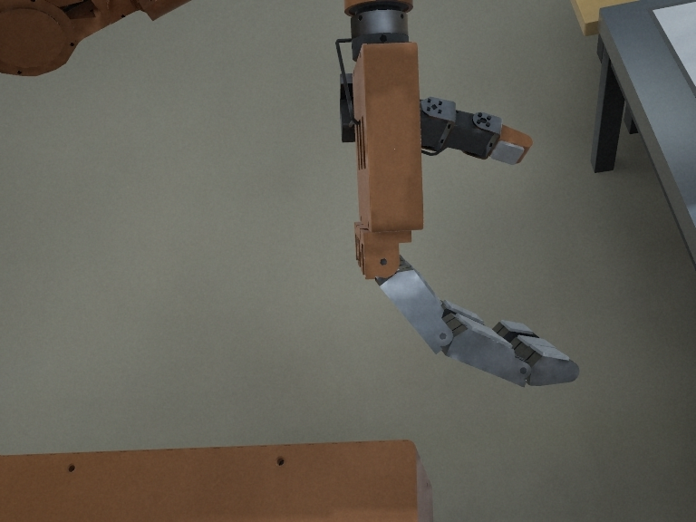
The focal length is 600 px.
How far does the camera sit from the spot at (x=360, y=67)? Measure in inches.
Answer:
16 in
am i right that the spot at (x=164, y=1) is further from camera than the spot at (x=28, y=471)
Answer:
nope
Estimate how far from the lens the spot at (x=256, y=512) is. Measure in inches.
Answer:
27 in
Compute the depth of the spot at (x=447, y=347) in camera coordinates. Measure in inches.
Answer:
17 in
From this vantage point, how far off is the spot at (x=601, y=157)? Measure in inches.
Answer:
49 in
